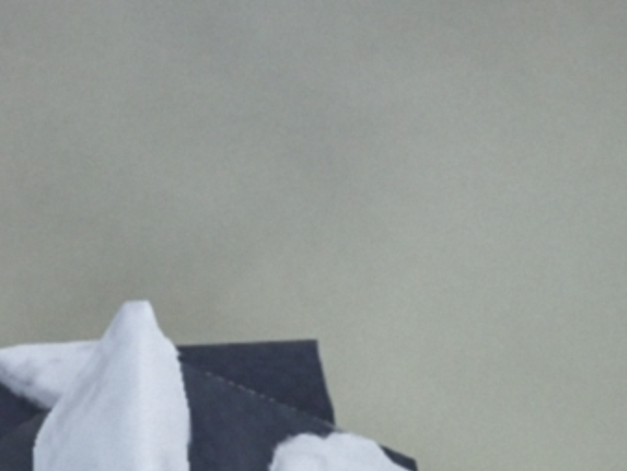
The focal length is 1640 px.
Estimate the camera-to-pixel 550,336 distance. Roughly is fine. ~28 centimetres
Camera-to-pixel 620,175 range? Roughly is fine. ~30 centimetres
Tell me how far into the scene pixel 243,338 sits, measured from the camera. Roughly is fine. ~28 centimetres
